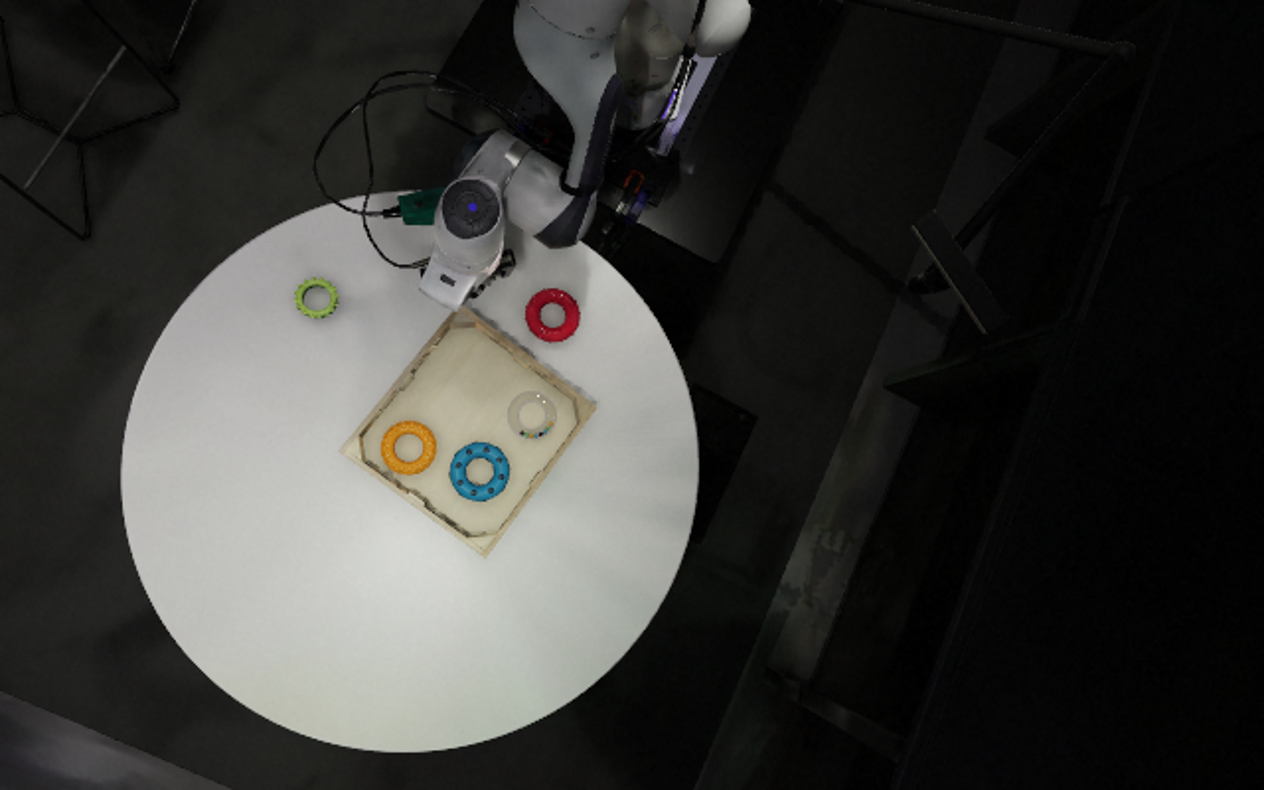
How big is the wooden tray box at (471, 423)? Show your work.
Actual size ~ 30.0 cm
Edge pixels: (411, 505), (525, 353)
Size in pixels = sqrt((525 - 411)**2 + (505 - 353)**2) = 190 px
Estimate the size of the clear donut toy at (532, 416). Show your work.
Actual size ~ 8.2 cm
Edge pixels: (532, 391), (532, 440)
Size in pixels = 440 - 391 = 49 px
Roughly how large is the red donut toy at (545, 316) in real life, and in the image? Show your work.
Actual size ~ 9.2 cm
Edge pixels: (525, 316), (580, 316)
Size in pixels = 580 - 525 = 55 px
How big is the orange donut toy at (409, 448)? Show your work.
Actual size ~ 8.5 cm
Edge pixels: (381, 448), (436, 448)
Size in pixels = 436 - 381 = 55 px
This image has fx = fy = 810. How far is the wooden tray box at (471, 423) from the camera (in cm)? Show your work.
Depth = focal length * actual size / size in pixels = 810 * 30.0 / 190 = 127.9 cm
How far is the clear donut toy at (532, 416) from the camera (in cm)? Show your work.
Depth = focal length * actual size / size in pixels = 810 * 8.2 / 49 = 135.6 cm
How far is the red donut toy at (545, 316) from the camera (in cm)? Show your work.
Depth = focal length * actual size / size in pixels = 810 * 9.2 / 55 = 135.5 cm
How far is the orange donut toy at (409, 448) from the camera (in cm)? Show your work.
Depth = focal length * actual size / size in pixels = 810 * 8.5 / 55 = 125.2 cm
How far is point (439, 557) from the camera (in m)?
1.306
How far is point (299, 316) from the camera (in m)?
1.306
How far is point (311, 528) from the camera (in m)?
1.273
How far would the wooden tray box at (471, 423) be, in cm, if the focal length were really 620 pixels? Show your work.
Depth = focal length * actual size / size in pixels = 620 * 30.0 / 190 = 97.9 cm
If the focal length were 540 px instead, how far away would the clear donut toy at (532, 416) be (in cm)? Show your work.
Depth = focal length * actual size / size in pixels = 540 * 8.2 / 49 = 90.4 cm
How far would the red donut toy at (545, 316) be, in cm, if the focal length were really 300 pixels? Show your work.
Depth = focal length * actual size / size in pixels = 300 * 9.2 / 55 = 50.2 cm
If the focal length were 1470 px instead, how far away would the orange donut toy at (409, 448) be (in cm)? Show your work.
Depth = focal length * actual size / size in pixels = 1470 * 8.5 / 55 = 227.2 cm
